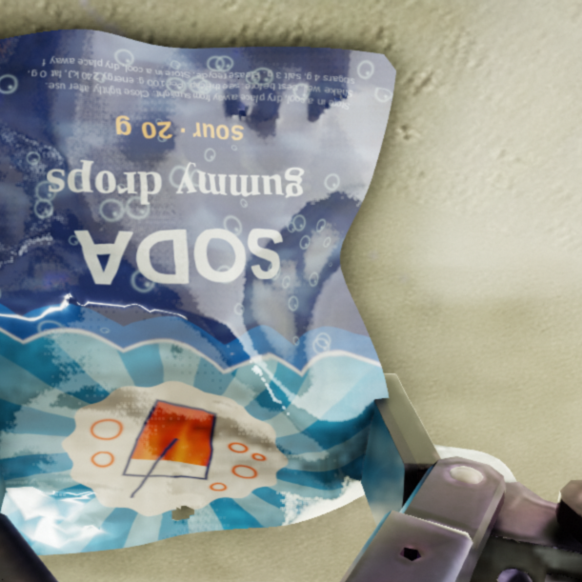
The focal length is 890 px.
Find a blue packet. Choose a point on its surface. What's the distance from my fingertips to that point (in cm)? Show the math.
Where the fingertips would meet: pixel (182, 397), depth ≈ 19.1 cm
Blue packet: pixel (140, 212), depth ≈ 14.7 cm
Ahead = object depth − fingertip depth = 14.7 − 19.1 = -4.4 cm
Right of the fingertips ≈ -0.8 cm
Down from the fingertips ≈ -3.5 cm
Total distance = √(ahead² + right² + down²) = √((-4.4)² + (-0.8)² + (-3.5)²) = 5.7 cm
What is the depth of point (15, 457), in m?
0.170
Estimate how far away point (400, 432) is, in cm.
15.5
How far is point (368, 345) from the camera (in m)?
0.169
